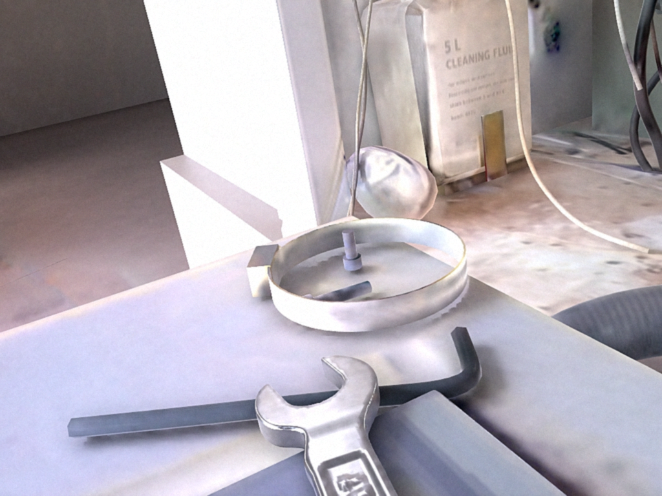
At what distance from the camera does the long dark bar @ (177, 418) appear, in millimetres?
182 millimeters
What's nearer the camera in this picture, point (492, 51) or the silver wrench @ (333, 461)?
the silver wrench @ (333, 461)
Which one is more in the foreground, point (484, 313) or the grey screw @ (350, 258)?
point (484, 313)
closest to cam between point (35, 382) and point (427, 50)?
point (35, 382)
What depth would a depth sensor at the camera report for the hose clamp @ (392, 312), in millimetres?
215 millimeters
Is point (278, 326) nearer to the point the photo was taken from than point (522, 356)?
nope
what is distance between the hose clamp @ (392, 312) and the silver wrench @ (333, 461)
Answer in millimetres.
80 millimeters
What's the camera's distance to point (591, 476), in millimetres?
146 millimeters
